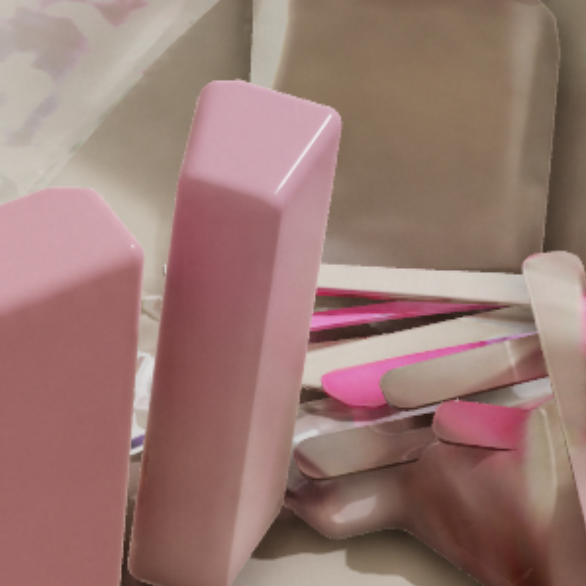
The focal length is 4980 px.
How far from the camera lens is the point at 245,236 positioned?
0.989 metres

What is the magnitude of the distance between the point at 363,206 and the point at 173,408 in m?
0.137

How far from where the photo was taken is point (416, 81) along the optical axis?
118.8 centimetres

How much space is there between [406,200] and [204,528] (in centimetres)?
13.6

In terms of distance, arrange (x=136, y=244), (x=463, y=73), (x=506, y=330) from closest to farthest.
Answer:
(x=136, y=244) < (x=506, y=330) < (x=463, y=73)

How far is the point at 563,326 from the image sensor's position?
1091 millimetres

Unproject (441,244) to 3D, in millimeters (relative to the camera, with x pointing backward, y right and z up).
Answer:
(-1142, 34, 11)

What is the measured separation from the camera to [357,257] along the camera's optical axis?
3.737ft

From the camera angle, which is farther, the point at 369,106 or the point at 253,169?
the point at 369,106

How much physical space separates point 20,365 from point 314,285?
85 millimetres

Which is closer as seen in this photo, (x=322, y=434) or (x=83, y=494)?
(x=83, y=494)

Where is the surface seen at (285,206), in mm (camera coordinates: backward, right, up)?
(-987, -2, 17)

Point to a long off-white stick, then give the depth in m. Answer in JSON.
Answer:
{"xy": [375, 277], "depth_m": 1.128}

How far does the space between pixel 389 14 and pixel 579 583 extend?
0.207 meters

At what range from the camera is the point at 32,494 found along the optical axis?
100.0cm

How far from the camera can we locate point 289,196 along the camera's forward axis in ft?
3.239

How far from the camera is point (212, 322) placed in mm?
1009

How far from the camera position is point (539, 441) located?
1.069 metres
